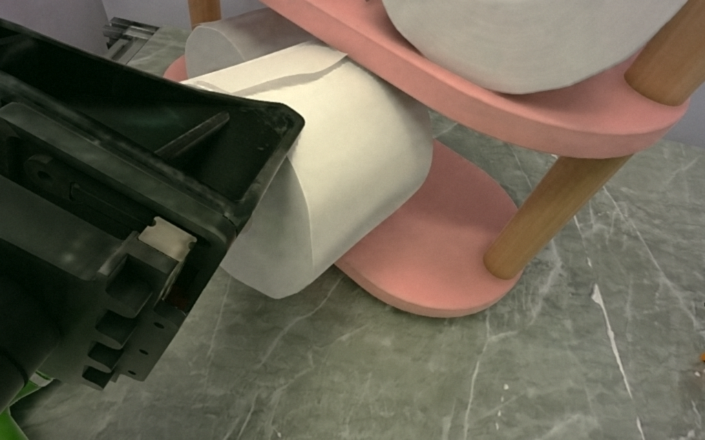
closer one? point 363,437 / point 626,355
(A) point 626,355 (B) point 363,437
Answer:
B
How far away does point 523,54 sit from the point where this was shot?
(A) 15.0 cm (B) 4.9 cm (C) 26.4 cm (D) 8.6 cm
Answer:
A
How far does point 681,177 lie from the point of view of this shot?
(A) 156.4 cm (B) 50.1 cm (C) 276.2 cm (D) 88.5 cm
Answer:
B
